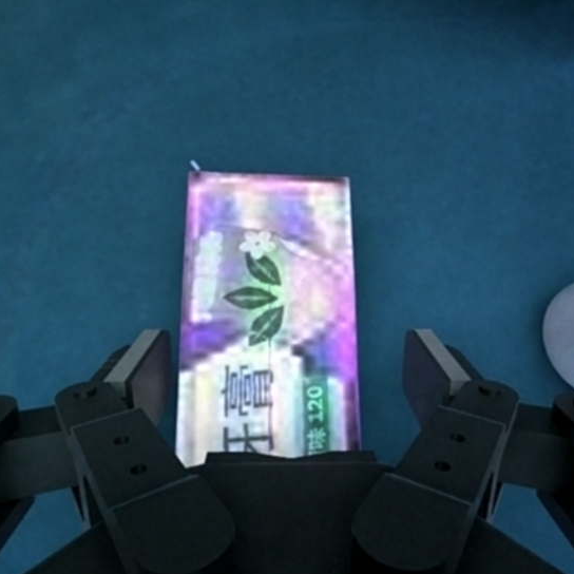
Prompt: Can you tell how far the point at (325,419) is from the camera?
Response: about 138mm

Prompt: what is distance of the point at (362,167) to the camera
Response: about 205mm

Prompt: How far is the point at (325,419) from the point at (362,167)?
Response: about 115mm

